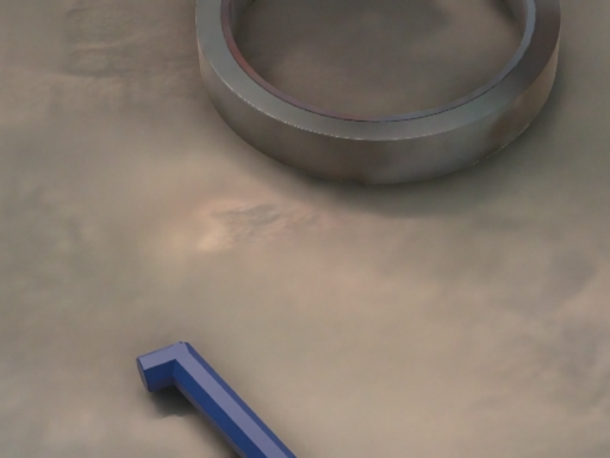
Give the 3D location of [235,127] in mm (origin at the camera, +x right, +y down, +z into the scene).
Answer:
(-17, -25, 469)

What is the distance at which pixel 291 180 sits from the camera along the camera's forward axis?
0.462 m

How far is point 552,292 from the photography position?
17.23 inches

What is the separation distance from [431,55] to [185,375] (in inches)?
4.80

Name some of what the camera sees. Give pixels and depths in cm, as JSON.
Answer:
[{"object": "ring", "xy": [321, 147], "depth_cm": 45.3}, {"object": "hanger", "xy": [238, 431], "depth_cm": 40.5}]

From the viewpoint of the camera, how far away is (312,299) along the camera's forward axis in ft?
1.438

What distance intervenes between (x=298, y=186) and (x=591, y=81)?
8.2cm

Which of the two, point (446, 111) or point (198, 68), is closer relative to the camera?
point (446, 111)

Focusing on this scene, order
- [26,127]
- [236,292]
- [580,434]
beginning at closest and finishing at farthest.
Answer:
[580,434], [236,292], [26,127]

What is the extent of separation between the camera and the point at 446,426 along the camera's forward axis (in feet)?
1.361

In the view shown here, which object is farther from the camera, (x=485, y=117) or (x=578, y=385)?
(x=485, y=117)

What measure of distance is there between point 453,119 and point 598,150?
4.0 cm

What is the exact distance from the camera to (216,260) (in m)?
0.447

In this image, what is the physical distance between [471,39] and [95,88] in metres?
0.098

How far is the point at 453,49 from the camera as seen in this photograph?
49.0 cm

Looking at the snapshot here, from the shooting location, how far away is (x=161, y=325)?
43.5 cm

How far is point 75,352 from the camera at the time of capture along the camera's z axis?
1.413ft

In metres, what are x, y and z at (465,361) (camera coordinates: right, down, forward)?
(0.036, 0.030, 0.426)
